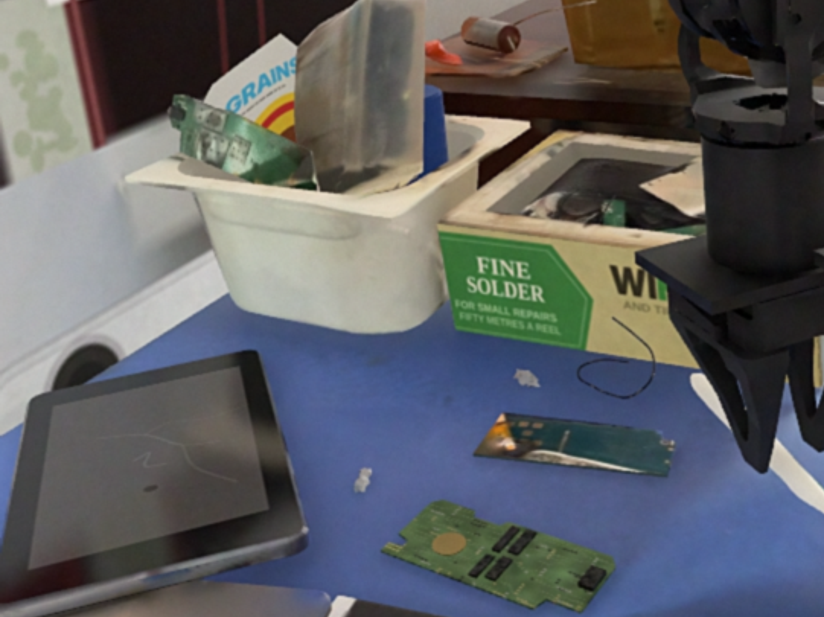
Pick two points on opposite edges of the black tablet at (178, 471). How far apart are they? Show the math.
Physical size ≈ 13.0 cm
Endpoints: (4, 514), (286, 446)
Apparent size = √((286 − 4)² + (514 − 446)²) = 290 px
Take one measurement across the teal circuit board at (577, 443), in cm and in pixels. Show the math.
Physical size ≈ 9.5 cm
Endpoints: (487, 434), (674, 454)
Apparent size = √((674 − 487)² + (454 − 434)²) = 188 px
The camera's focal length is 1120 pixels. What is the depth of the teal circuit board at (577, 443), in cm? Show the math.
Depth = focal length × physical size ÷ apparent size = 1120 × 9.5 ÷ 188 = 56.6 cm
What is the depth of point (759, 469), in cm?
49.7
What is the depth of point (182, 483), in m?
0.526
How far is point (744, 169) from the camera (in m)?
0.451
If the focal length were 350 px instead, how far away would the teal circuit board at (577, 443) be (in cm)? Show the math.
Depth = focal length × physical size ÷ apparent size = 350 × 9.5 ÷ 188 = 17.7 cm
